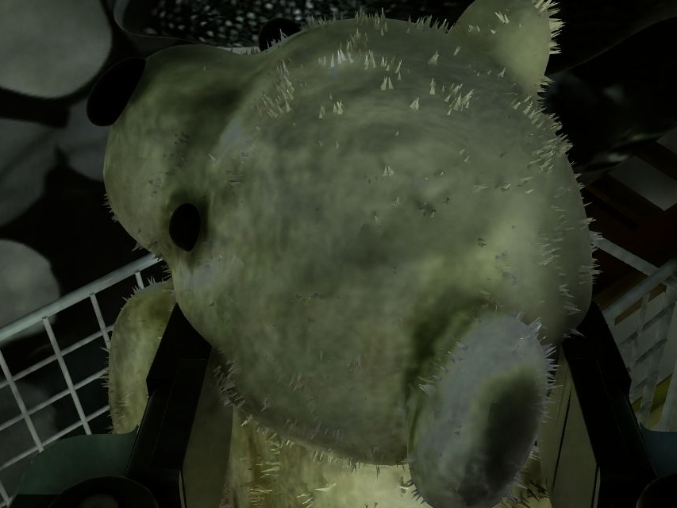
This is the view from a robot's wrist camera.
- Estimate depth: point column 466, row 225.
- about 110 millimetres
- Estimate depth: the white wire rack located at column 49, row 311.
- about 488 millimetres
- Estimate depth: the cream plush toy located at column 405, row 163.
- about 110 millimetres
